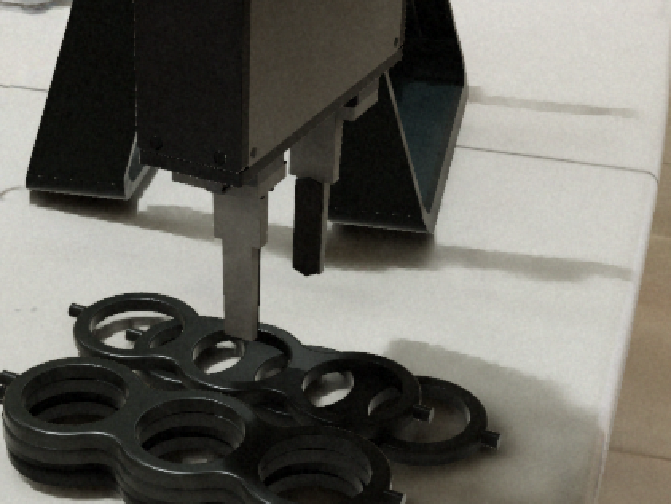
Input: How far is the spot at pixel x=72, y=53 from me, looking through this camera?
Output: about 774 mm
Input: Can you tell how far the spot at pixel x=179, y=318 is from the camera?
Output: about 703 mm
Input: Estimate depth: the spot at pixel x=431, y=450.
Output: about 623 mm
Input: Find the depth of the spot at pixel x=325, y=102.
Output: about 587 mm
Input: Give me the range from the camera to the spot at pixel x=112, y=297.
Output: about 710 mm
Input: i need the depth for the spot at pixel x=378, y=356
Output: about 673 mm
